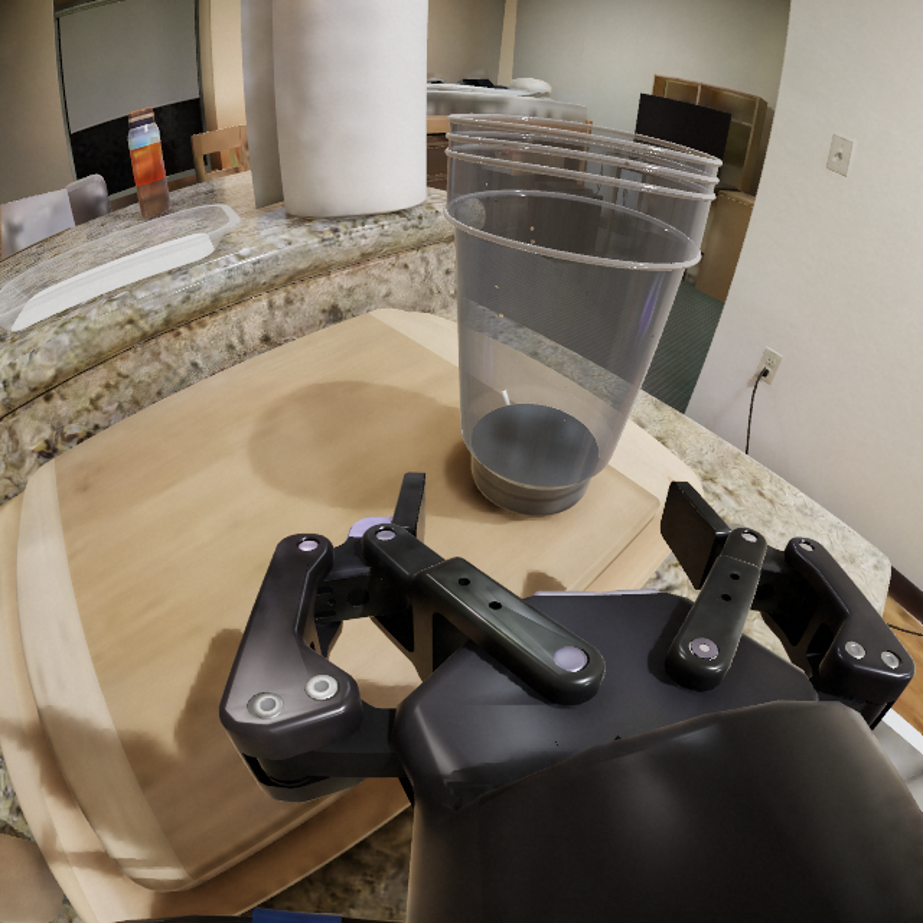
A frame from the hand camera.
TCP lateral offset to the clear plastic tray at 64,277: Left 38.5 cm.
approach-axis distance from the gripper tips to the clear plastic tray: 17.1 cm.
three-part fingertip move to the spot at 416,307: Left 7.9 cm; up 3.9 cm; forward 31.5 cm.
the spot at 354,15 from gripper fingertips: 35.7 cm.
the spot at 659,587 ahead of fingertips along the tool axis: 4.0 cm.
the spot at 659,587 left/right of gripper: Right.
